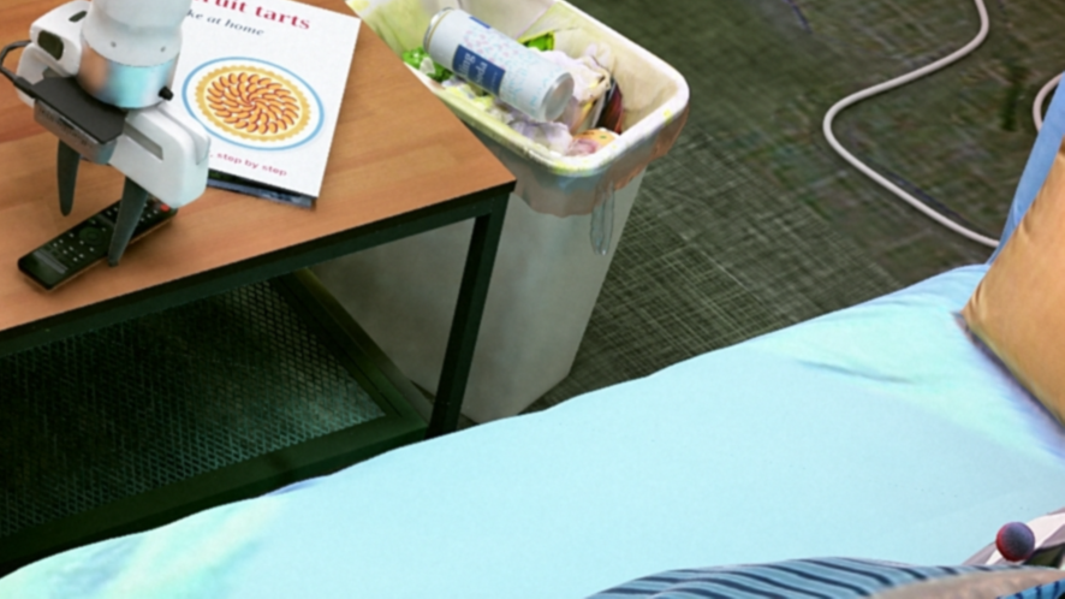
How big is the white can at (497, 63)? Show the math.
True size ≈ 15.9 cm
Opposite edges: (429, 25), (567, 104)
Size in the image = sqrt((567 - 429)^2 + (104 - 25)^2) = 159 px
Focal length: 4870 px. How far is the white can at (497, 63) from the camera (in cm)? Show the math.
Depth = focal length * true size / size in the image = 4870 * 15.9 / 159 = 487.0 cm
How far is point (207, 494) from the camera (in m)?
4.620
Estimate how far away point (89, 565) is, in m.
4.092
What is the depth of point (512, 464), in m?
4.284
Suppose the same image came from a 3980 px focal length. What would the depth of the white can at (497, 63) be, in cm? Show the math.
Depth = focal length * true size / size in the image = 3980 * 15.9 / 159 = 398.0 cm
